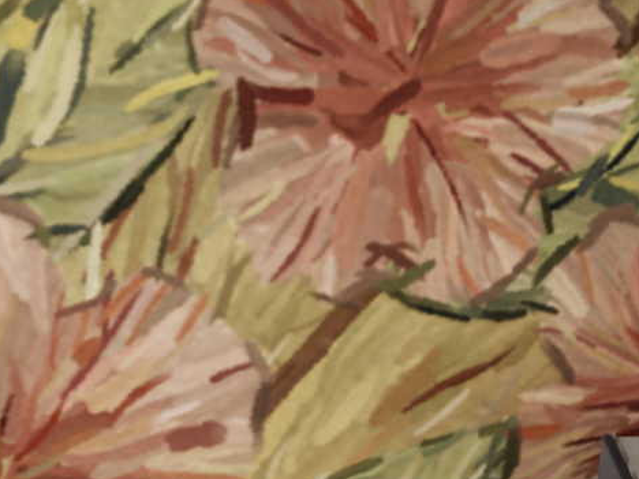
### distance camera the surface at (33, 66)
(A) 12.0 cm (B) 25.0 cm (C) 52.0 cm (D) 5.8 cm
B

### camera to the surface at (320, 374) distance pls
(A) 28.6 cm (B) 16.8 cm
A

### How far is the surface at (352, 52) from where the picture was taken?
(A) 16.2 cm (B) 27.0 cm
B

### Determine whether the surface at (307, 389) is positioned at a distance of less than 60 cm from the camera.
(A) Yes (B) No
A

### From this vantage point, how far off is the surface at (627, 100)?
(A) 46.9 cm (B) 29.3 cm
B

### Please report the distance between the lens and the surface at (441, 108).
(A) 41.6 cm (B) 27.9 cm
B

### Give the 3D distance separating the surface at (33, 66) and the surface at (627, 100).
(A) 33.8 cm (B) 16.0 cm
B

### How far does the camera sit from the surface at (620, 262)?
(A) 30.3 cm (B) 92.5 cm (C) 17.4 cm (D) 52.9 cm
A

